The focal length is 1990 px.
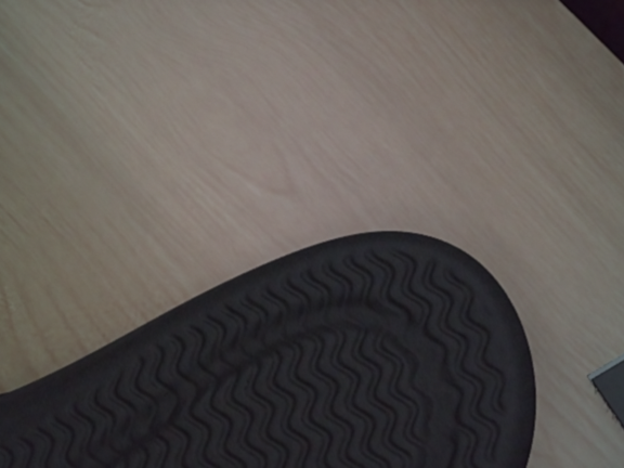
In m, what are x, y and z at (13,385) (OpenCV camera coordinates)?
(-0.098, 0.050, 0.657)

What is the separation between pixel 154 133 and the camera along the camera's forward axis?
692 mm

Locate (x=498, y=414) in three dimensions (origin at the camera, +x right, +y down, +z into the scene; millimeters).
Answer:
(54, 52, 573)

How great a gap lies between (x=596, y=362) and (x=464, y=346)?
0.101 meters

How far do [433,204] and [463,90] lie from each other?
0.148 ft

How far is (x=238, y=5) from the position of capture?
2.335 feet

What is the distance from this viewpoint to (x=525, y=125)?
699 mm

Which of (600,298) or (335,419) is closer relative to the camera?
(335,419)

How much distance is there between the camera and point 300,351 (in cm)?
58.6

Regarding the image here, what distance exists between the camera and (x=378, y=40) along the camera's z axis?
0.709 meters

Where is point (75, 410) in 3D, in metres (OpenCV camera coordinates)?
(-0.071, 0.052, 0.593)

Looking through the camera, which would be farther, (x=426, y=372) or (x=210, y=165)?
(x=210, y=165)

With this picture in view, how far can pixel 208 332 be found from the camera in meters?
0.591

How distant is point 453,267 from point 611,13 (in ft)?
1.797

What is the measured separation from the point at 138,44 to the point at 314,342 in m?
0.167

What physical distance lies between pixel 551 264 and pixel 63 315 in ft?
0.546

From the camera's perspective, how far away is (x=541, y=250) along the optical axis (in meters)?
0.682

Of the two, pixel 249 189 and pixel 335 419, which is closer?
pixel 335 419

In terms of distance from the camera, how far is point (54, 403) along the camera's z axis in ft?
1.954

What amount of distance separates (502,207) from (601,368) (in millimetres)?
66

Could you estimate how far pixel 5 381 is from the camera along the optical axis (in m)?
0.657
